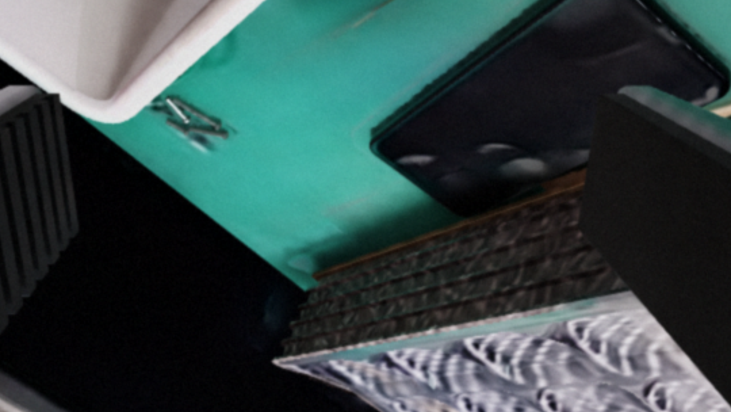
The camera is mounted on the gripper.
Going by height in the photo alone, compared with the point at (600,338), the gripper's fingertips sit higher.
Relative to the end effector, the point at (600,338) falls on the right.
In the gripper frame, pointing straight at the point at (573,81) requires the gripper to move down.
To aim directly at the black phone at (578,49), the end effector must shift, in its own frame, down.
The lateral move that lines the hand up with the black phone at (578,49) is 108mm to the right.
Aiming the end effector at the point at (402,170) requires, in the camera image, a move down.
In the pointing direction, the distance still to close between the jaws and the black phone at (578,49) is 189mm.
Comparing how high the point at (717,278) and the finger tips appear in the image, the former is lower.
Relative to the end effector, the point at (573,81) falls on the right.
